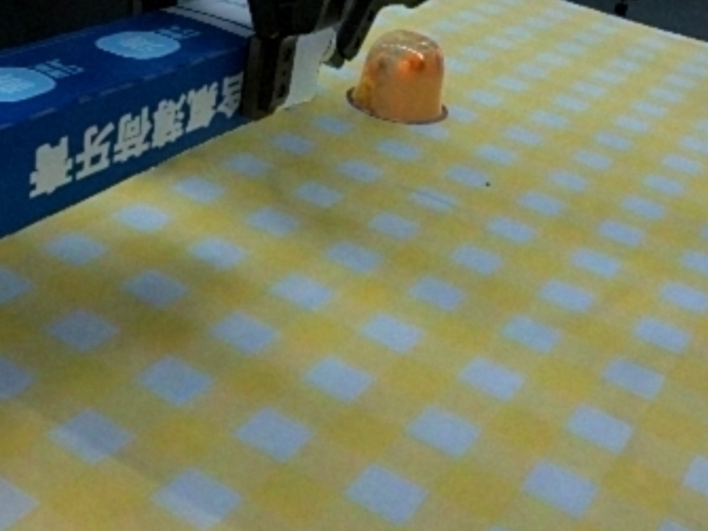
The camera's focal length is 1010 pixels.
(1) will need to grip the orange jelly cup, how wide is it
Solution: 65mm
